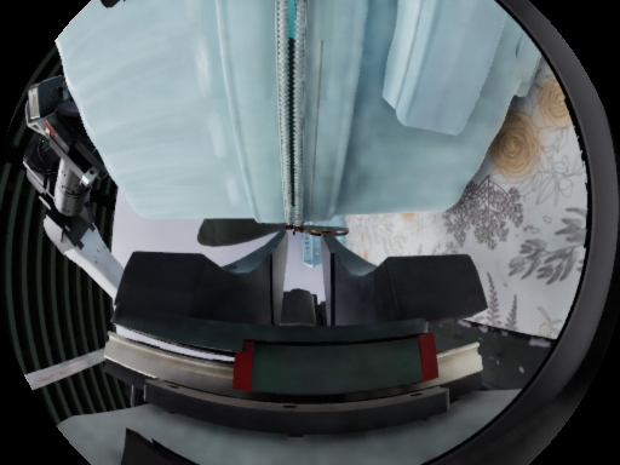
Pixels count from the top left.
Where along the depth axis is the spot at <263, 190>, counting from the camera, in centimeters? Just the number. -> 10.1
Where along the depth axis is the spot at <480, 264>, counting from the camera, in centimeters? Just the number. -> 12.0
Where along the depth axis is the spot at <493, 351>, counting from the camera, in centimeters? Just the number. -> 9.5
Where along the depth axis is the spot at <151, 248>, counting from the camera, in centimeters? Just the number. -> 70.1
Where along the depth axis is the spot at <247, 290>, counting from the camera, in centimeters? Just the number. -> 6.5
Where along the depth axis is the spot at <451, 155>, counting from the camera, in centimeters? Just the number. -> 9.2
